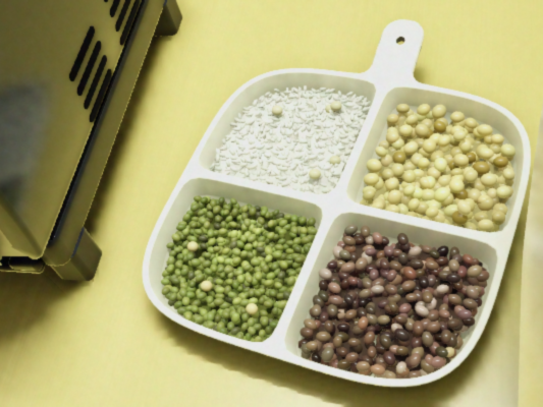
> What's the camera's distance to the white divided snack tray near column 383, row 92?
39.5cm
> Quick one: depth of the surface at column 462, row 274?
33.6cm
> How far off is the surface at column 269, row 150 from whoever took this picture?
40.2cm
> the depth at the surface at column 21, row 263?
36.4cm
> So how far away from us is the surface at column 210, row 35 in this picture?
47.6cm
